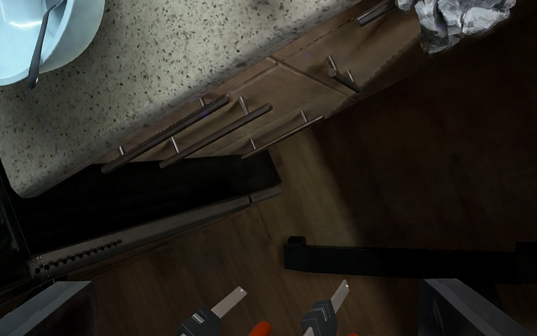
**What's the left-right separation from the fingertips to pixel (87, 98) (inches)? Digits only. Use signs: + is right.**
-7.4

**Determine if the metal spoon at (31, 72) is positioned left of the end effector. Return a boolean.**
true

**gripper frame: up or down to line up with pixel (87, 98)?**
up

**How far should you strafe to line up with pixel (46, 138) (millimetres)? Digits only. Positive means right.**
-244

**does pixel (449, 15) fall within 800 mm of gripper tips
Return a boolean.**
true

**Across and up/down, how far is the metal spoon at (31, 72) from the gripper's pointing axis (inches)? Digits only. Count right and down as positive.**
[-7.5, -3.9]

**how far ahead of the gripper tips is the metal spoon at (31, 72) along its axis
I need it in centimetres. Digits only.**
25.1

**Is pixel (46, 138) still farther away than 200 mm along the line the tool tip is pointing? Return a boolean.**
true

